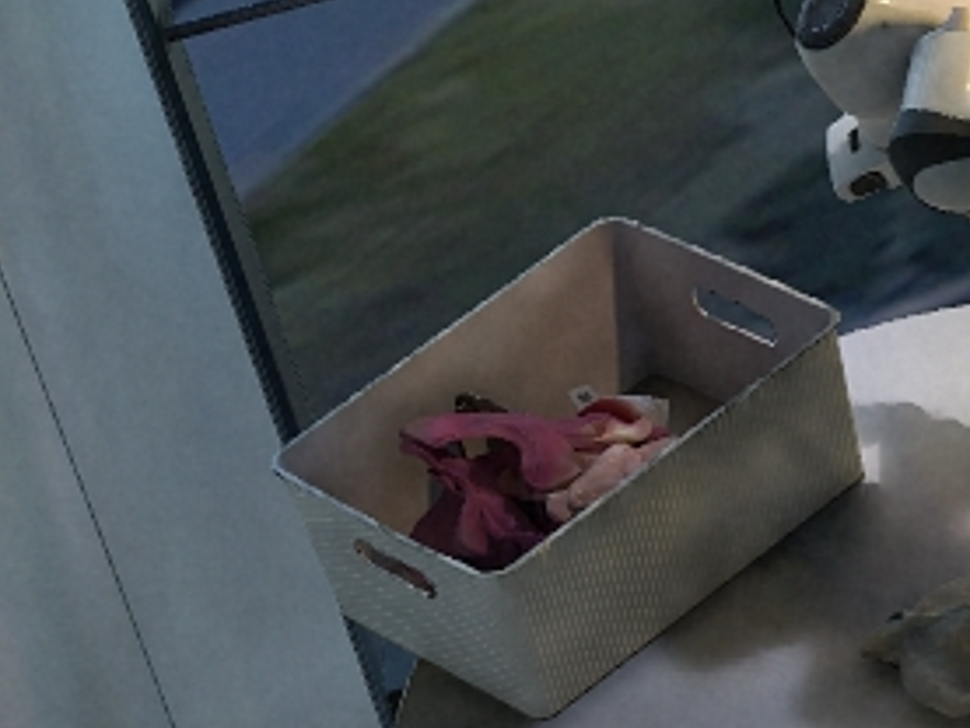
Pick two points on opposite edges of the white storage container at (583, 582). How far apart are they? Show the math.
True size ≈ 44.1 cm
Opposite edges: (361, 625), (803, 294)
Apparent size = √((803 - 361)² + (625 - 294)²) = 552 px
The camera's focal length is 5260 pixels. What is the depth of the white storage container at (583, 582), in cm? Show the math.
Distance from the camera = focal length × true size / apparent size = 5260 × 44.1 / 552 = 420.2 cm
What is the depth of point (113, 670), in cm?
430.2
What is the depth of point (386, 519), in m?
4.279
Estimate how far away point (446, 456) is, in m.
4.188
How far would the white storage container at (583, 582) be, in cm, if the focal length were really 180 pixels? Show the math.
Distance from the camera = focal length × true size / apparent size = 180 × 44.1 / 552 = 14.4 cm
